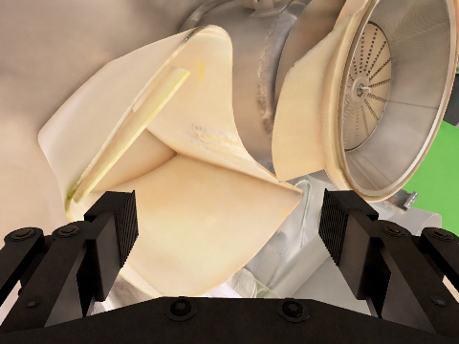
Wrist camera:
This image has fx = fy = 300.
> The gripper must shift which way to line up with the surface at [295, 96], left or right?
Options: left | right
right
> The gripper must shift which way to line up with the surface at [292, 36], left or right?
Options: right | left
right
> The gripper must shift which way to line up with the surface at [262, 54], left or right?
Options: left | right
right
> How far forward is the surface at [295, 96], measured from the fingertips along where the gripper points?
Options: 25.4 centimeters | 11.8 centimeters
11.8 centimeters
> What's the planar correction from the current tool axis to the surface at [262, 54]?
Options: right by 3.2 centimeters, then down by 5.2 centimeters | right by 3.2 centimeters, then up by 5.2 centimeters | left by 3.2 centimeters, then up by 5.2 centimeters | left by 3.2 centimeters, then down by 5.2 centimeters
right by 3.2 centimeters, then up by 5.2 centimeters
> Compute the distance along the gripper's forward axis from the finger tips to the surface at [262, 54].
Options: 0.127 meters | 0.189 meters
0.189 meters
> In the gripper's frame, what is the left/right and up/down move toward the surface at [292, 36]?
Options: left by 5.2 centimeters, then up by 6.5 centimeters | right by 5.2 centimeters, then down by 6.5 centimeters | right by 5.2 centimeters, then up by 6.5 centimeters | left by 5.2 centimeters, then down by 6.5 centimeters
right by 5.2 centimeters, then up by 6.5 centimeters
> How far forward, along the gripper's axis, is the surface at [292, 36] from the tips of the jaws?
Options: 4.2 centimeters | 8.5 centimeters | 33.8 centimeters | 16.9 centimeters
16.9 centimeters
